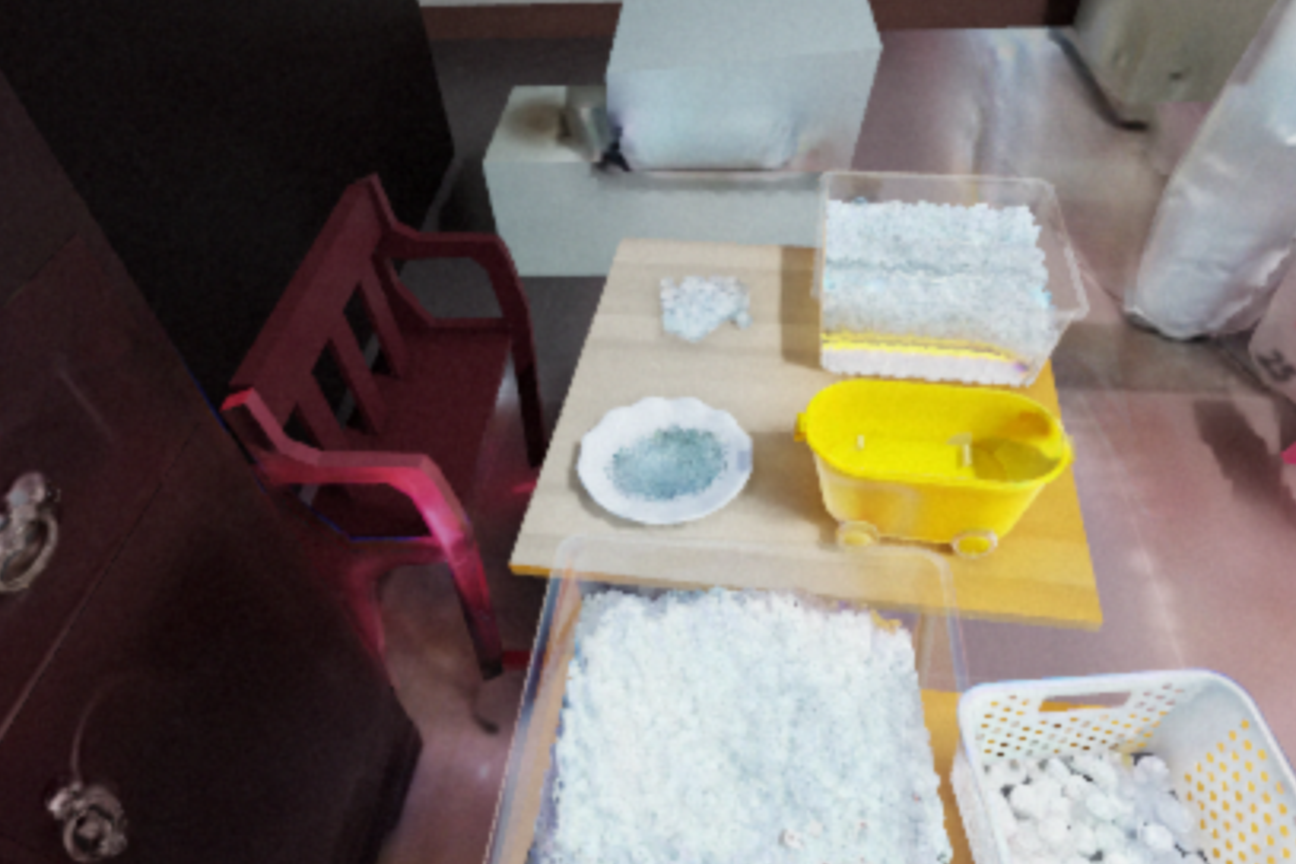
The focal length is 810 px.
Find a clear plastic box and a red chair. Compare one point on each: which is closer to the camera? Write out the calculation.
Clear plastic box: pixel (957, 767), depth ≈ 53.9 cm
Red chair: pixel (398, 497), depth ≈ 105.7 cm
Depths: 53.9 < 105.7
Closer to the camera: clear plastic box
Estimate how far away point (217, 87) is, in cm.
129.4
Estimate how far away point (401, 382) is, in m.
1.205
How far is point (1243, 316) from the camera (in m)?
1.724
